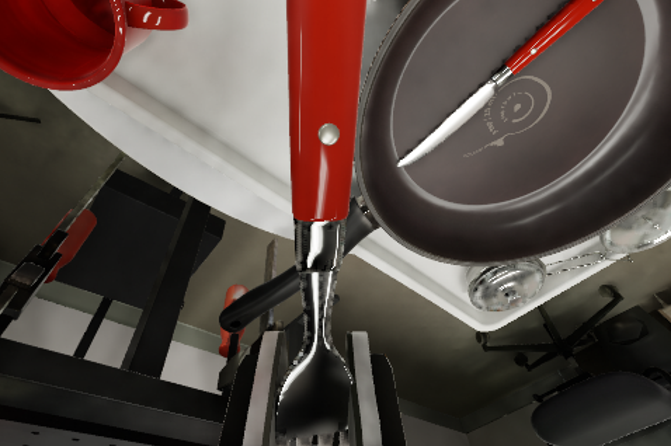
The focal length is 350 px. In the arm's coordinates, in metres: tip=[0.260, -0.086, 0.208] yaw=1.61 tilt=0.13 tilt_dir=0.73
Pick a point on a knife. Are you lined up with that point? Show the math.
Knife: pixel (536, 44)
Where the gripper would land: (300, 103)
Error right in the picture ~ 0.192 m
Error up in the picture ~ 0.049 m
Picture right, in the arm's axes = (cos(yaw), sin(yaw)) = (cos(1.61), sin(1.61)) = (-0.039, 0.999)
Picture up, in the arm's axes = (-sin(yaw), cos(yaw)) = (-0.999, -0.039)
Move = error right * picture right + error up * picture up = 0.192 * (-0.039, 0.999) + 0.049 * (-0.999, -0.039) = (-0.056, 0.190) m
Target = tip + move = (0.260, -0.086) + (-0.056, 0.190) = (0.204, 0.104) m
Length of the move = sqrt((-0.056)**2 + 0.190**2) = 0.198 m
Lined up (within 0.02 m)? 0.198 >= 0.02, so no
